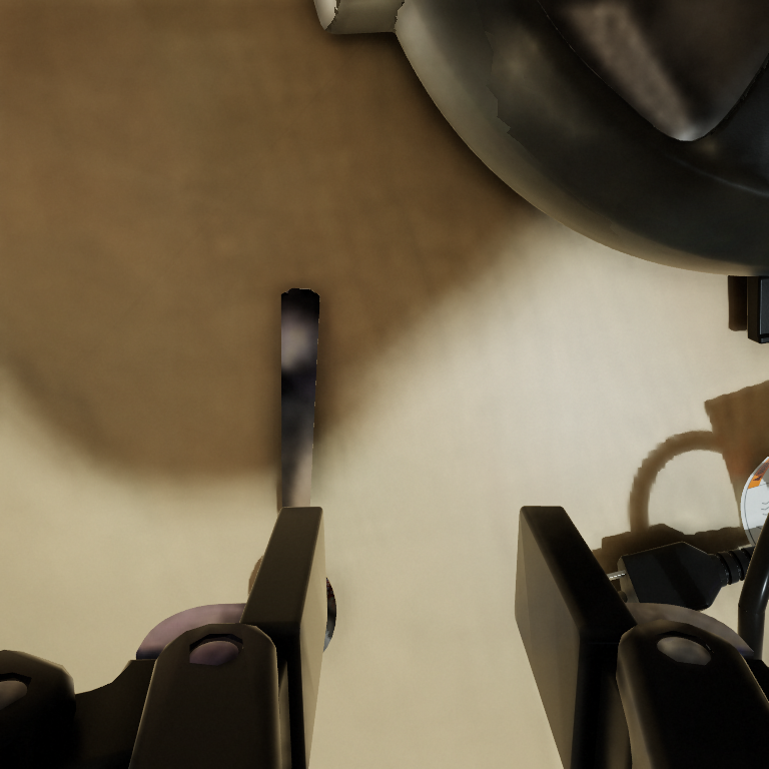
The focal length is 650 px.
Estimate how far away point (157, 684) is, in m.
0.060
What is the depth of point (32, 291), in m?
0.223
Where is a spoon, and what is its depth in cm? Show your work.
Location: (292, 385)
Opposite edges: (281, 398), (315, 398)
Apparent size = 315 - 281 = 34 px
True size ≈ 1.2 cm
Distance from the camera = focal length * true size / apparent size = 650 * 1.2 / 34 = 22.9 cm
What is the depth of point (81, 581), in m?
0.249
